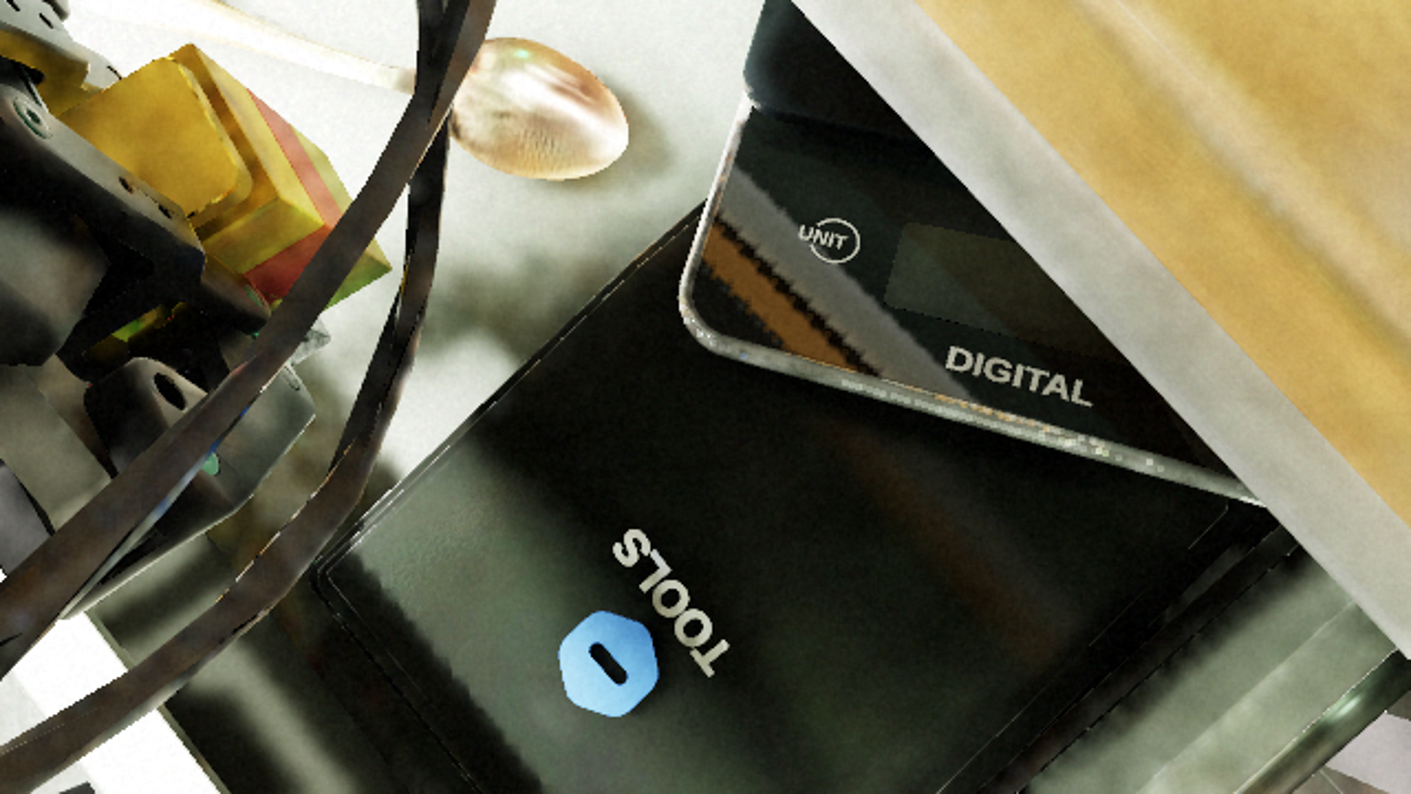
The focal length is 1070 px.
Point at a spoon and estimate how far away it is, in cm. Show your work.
Pixel: (519, 100)
Edge pixels: (515, 173), (571, 59)
Apparent size = √((571 − 515)² + (173 − 59)²) = 127 px
Physical size ≈ 3.1 cm
Depth = focal length × physical size / apparent size = 1070 × 3.1 / 127 = 26.1 cm
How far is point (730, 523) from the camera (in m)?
0.24
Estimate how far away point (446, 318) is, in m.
0.27
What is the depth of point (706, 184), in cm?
27.0
